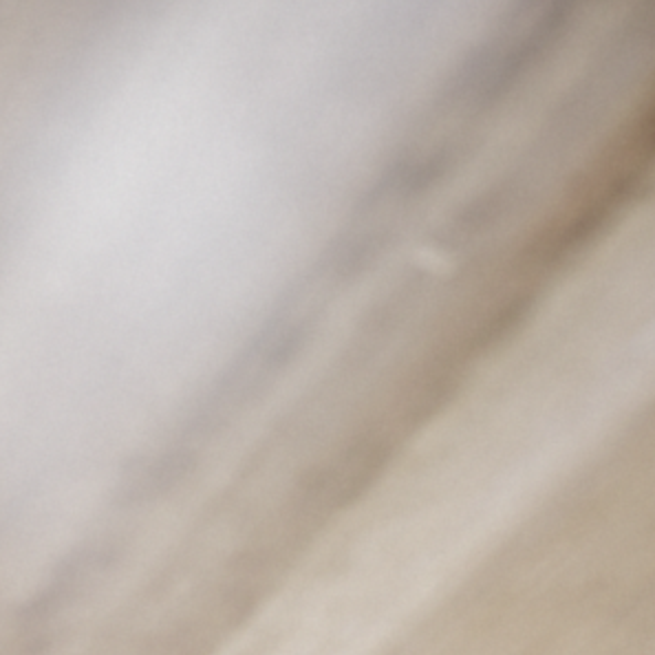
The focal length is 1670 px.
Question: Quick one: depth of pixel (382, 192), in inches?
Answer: 4.4 in

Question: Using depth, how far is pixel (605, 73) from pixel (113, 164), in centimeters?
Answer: 3.2 cm

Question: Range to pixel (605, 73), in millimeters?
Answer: 108 mm

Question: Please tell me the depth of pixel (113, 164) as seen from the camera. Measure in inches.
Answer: 4.3 in

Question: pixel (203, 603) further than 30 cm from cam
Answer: nope

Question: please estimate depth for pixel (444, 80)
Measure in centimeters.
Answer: 10.7 cm

